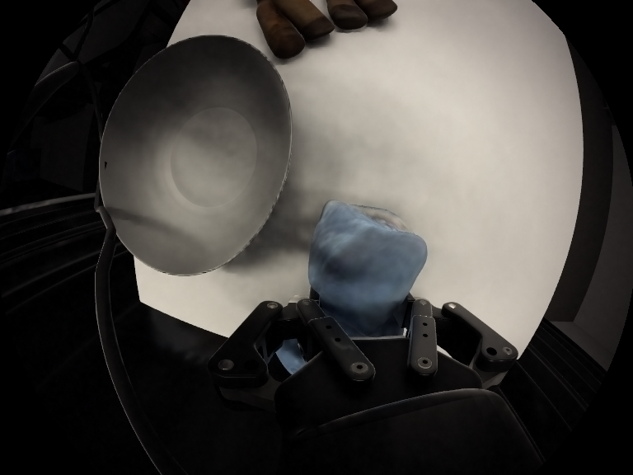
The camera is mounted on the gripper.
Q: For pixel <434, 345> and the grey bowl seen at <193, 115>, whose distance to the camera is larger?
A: the grey bowl seen at <193, 115>
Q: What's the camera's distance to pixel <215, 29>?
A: around 5.5 inches
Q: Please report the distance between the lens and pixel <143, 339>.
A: around 13.4 inches
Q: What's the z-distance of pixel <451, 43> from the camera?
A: around 5.2 inches
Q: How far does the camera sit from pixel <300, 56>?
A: around 5.9 inches
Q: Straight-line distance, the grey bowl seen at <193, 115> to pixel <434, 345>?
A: around 9.5 inches
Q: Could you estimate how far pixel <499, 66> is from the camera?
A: around 5.2 inches
